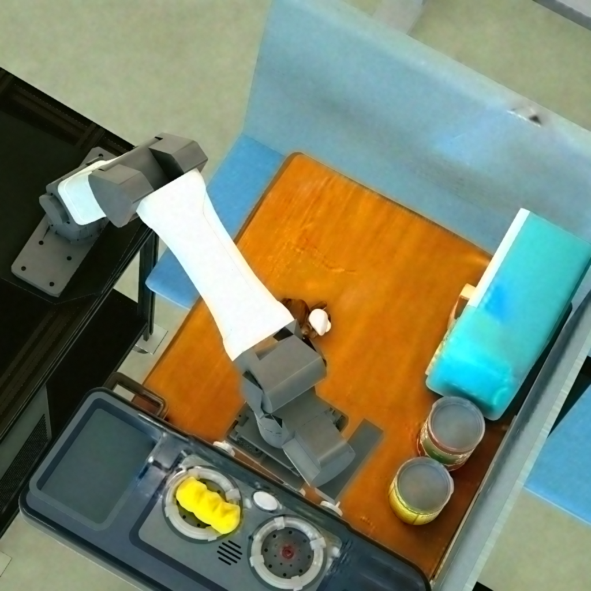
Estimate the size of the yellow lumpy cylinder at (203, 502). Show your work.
True size ≈ 8.0 cm
Edge pixels: (178, 487), (237, 524)
Apparent size = √((237 − 178)² + (524 − 487)²) = 70 px
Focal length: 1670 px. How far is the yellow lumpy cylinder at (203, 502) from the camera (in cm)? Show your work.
Distance = focal length × true size / apparent size = 1670 × 8.0 / 70 = 190.9 cm
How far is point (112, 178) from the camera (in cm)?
164.1
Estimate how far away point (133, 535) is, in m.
1.891
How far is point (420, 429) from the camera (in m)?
2.019
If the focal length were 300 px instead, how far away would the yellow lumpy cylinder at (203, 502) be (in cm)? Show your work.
Distance = focal length × true size / apparent size = 300 × 8.0 / 70 = 34.3 cm
